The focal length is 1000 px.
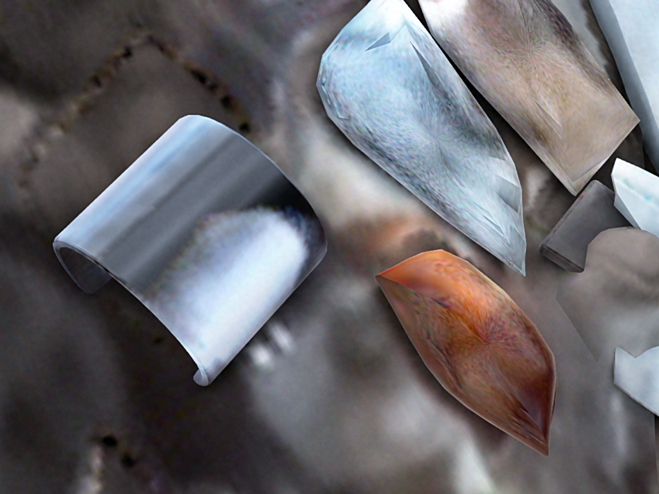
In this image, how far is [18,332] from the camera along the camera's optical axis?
0.240m

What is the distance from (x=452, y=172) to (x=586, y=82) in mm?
52

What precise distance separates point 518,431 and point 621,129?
0.101 metres

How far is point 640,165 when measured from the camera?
0.307 meters

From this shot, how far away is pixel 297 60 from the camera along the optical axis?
0.285 meters

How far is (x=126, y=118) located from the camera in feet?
0.864

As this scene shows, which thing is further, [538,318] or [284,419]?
[538,318]

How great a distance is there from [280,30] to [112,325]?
0.317ft

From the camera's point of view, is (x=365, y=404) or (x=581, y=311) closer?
(x=365, y=404)

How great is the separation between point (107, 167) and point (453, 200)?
93mm

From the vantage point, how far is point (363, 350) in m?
0.254

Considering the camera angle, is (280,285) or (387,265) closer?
(280,285)

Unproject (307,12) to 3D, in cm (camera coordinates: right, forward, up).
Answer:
(-0.6, 28.8, 6.8)

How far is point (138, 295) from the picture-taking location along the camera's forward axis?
0.214 m

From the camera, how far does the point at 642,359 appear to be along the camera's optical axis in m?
0.276

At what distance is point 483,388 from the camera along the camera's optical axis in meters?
0.243

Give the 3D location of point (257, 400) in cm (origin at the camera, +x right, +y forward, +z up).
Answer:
(-1.8, 24.2, -3.7)
